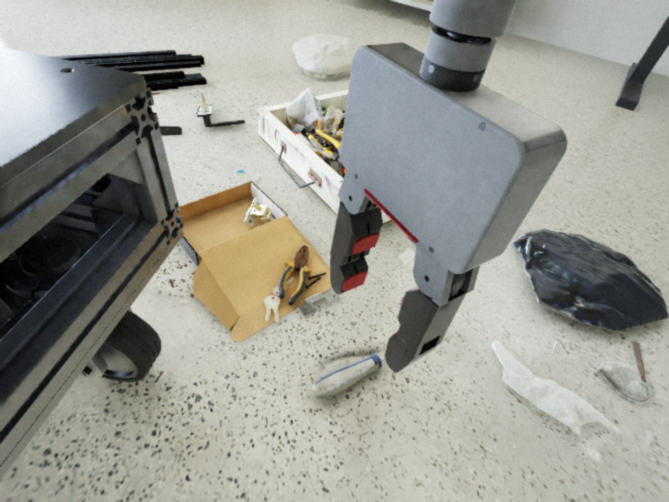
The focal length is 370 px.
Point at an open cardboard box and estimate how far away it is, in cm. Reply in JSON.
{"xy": [232, 287], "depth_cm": 65.6}
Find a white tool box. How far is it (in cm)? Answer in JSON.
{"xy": [284, 143], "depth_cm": 93.0}
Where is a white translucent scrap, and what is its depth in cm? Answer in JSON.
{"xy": [551, 400], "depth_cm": 56.6}
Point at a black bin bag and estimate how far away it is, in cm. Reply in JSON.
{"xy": [551, 259], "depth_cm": 75.7}
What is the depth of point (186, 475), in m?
0.46
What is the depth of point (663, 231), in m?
0.94
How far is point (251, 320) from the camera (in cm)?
62.4
